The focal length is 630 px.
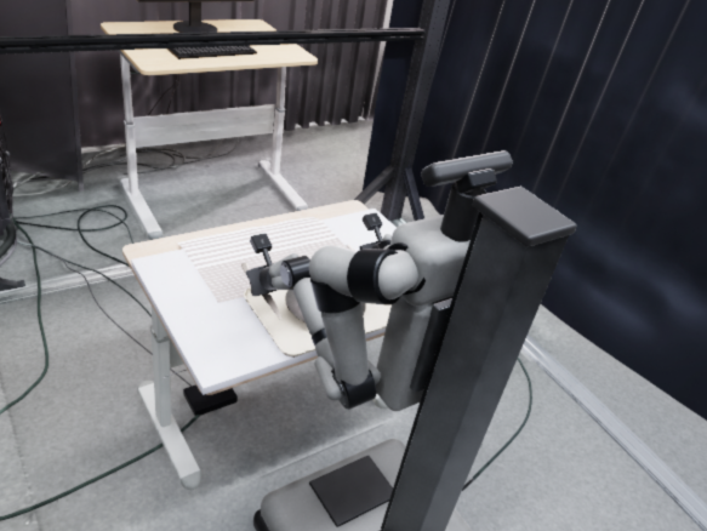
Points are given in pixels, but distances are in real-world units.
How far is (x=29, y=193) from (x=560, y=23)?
247.3 centimetres

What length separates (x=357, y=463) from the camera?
178.7cm

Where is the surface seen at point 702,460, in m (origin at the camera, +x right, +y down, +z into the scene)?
(1.250, 0.697, 2.251)

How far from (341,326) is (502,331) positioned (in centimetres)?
29.1

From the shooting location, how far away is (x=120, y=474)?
1865 millimetres

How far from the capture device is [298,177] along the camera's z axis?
3.481 m

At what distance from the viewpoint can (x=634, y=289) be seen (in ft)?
8.148

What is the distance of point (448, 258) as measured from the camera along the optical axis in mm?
1098

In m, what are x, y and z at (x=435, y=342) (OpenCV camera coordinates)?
(0.156, 0.145, 1.188)

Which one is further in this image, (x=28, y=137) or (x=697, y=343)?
(x=28, y=137)

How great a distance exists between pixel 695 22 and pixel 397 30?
109.4 cm

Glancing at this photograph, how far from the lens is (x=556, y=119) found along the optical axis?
2.637m

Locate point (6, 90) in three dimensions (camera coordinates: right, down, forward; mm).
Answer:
(-1524, -770, 2781)

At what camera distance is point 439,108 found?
3193mm

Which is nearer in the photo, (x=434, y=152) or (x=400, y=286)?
(x=400, y=286)

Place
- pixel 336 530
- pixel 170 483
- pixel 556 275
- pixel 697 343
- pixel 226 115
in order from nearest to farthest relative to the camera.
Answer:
pixel 336 530
pixel 170 483
pixel 697 343
pixel 556 275
pixel 226 115

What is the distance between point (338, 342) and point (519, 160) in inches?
75.60

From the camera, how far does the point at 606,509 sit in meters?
2.019

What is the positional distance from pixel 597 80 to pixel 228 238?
1.550 m

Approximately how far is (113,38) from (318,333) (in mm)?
1331

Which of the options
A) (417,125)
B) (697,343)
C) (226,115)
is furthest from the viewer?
(226,115)

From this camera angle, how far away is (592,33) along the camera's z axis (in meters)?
2.421

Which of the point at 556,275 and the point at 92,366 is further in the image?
the point at 556,275
